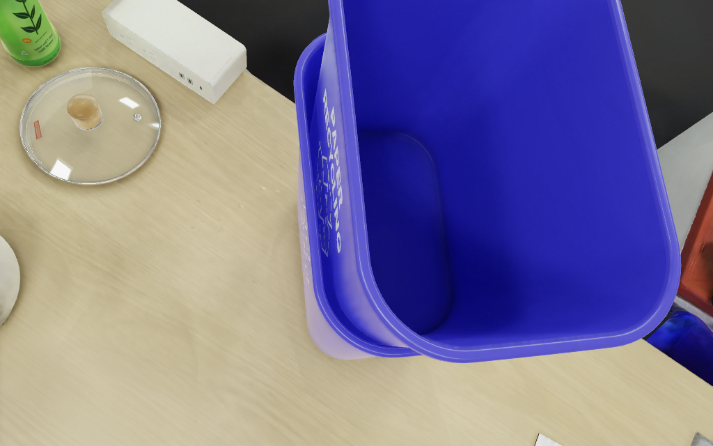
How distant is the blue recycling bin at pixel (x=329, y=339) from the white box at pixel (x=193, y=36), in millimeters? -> 458mm
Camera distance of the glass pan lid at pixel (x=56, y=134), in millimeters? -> 713mm
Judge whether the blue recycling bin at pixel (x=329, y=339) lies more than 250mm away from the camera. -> Yes
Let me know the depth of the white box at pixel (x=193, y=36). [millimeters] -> 753mm
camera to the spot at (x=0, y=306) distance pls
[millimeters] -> 625mm
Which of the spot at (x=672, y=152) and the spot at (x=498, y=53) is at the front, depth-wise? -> The spot at (x=498, y=53)
